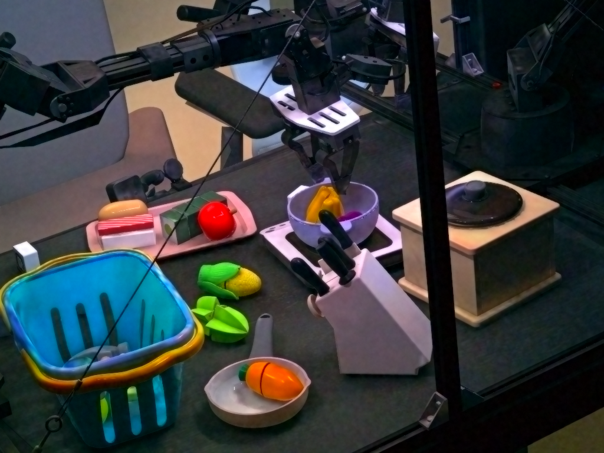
### Find the depth of the dark pot lid at (476, 210). Tell me briefly.
I'd say 201 centimetres.

### Find the depth of the white knife block at (355, 311). Tell me briefly.
I'd say 189 centimetres.

### Find the depth of the toy sharpening steel at (344, 278). Tell me briefly.
I'd say 188 centimetres.

### Find the depth of pixel (554, 193). Tell me briefly.
I'd say 226 centimetres.

### Find the depth of the orange carrot at (255, 381). Tell me briefly.
I'd say 190 centimetres.

